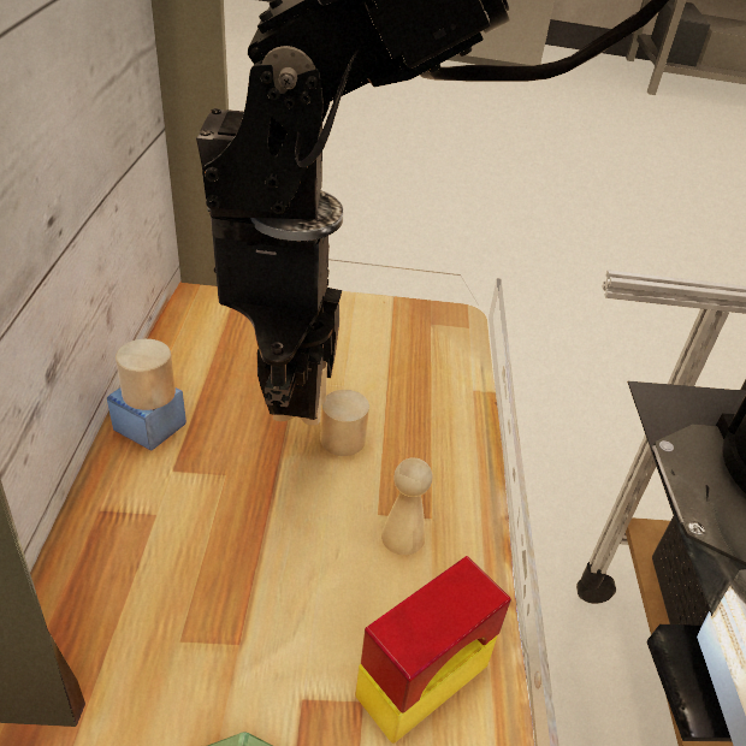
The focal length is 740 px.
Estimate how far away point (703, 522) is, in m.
0.425
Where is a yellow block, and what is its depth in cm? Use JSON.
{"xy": [463, 658], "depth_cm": 33.4}
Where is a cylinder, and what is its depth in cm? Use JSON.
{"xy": [143, 356], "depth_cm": 41.0}
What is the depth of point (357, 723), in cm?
33.4
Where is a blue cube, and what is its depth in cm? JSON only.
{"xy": [130, 422], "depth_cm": 42.7}
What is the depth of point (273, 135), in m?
0.293
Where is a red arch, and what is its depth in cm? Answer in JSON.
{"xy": [445, 619], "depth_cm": 31.4}
